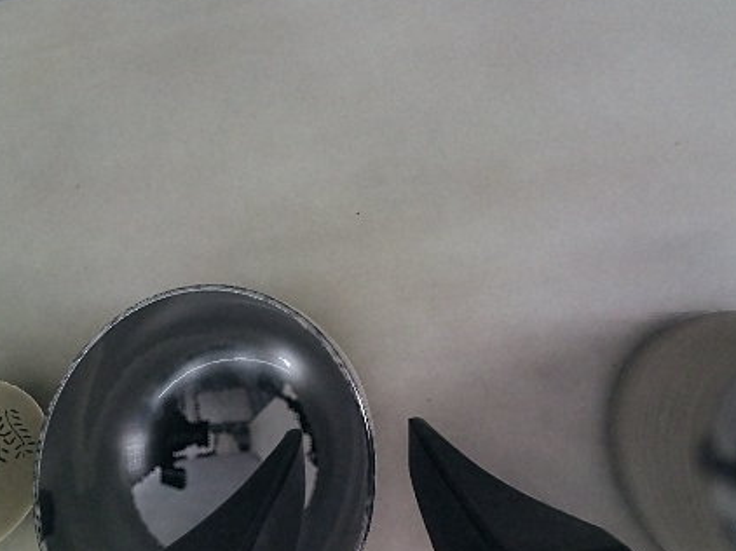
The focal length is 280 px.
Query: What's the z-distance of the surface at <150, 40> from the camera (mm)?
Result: 238 mm.
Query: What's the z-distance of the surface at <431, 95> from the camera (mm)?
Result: 199 mm.
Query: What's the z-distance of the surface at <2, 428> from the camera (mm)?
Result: 145 mm.
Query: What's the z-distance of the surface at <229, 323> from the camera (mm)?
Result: 148 mm.
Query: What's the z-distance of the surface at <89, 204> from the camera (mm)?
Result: 212 mm.
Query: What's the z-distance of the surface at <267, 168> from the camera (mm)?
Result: 201 mm.
